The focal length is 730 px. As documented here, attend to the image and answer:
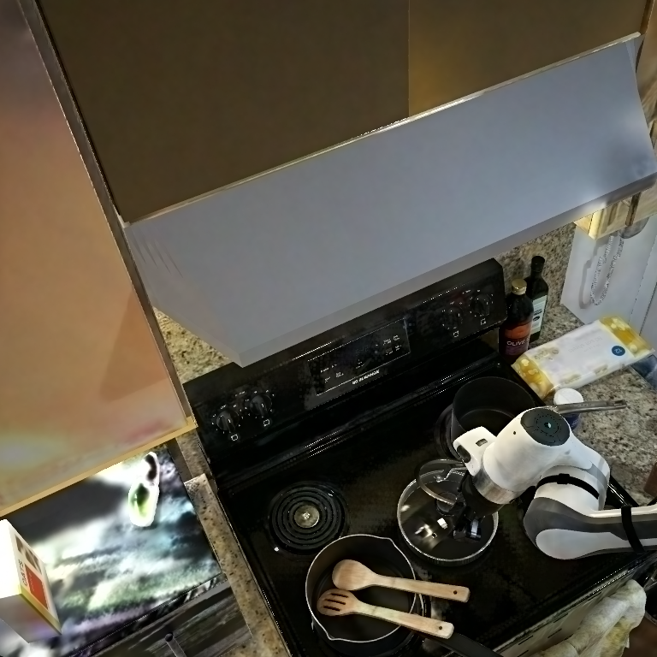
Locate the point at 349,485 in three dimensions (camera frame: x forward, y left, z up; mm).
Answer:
(1613, -46, -346)

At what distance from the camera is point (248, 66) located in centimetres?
77.5

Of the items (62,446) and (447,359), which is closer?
(62,446)

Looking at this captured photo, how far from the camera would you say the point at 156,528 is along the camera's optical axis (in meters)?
1.33

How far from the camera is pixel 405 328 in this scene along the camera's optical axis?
158.0 centimetres

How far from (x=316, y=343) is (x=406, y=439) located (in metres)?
0.34

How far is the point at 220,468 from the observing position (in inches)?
62.88

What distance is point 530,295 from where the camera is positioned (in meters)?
1.77

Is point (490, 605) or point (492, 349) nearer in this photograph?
point (490, 605)

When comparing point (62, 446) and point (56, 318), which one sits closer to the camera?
point (56, 318)

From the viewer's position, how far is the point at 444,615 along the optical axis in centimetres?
140.6

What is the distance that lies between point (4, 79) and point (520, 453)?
819mm

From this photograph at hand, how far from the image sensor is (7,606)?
1.10 meters

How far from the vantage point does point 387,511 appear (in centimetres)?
156.2

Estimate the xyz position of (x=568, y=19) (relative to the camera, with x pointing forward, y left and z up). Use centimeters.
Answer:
(94.6, -31.0, 39.9)

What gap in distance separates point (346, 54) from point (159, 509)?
2.939 feet

